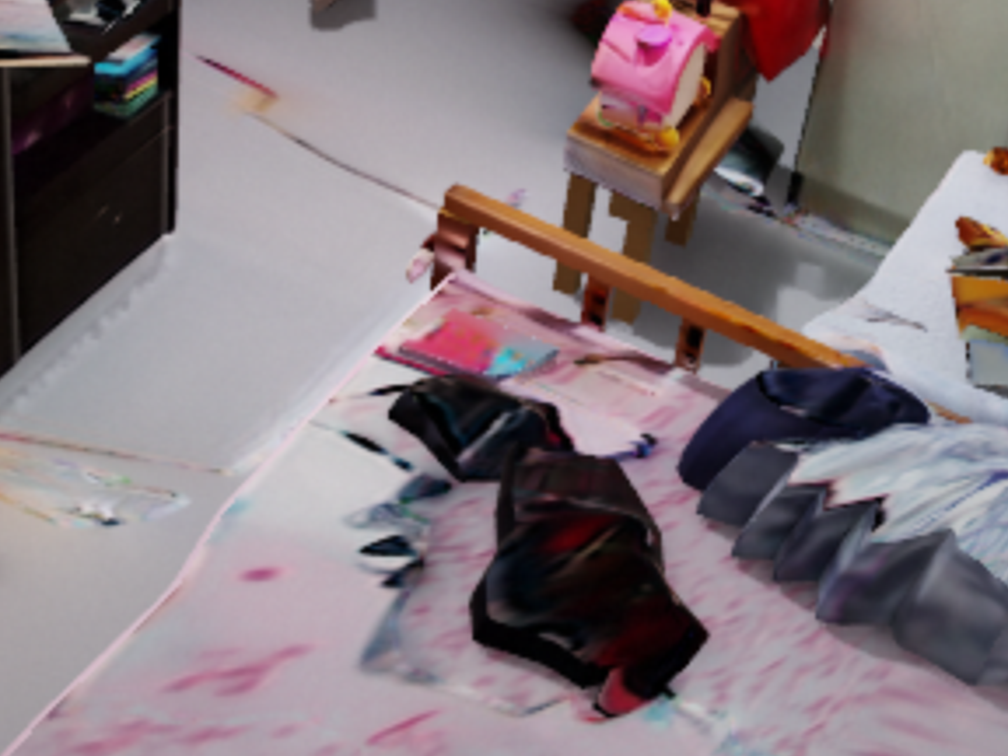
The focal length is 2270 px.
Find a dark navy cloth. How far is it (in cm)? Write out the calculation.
Position in the image: (726, 435)
Endpoints: (686, 445), (901, 381)
Size in pixels = √((901 − 686)² + (445 − 381)²) = 224 px
Actual size ≈ 28.9 cm
Depth = focal length × actual size / size in pixels = 2270 × 28.9 / 224 = 292.9 cm
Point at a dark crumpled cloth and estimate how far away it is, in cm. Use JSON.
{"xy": [533, 596], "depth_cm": 264.2}
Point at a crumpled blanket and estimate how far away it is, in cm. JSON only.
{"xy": [922, 512], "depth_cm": 269.5}
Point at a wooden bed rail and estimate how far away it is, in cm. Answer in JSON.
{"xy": [670, 295], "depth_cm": 301.6}
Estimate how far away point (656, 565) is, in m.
2.706
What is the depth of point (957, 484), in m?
2.728
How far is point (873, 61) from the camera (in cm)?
397.5
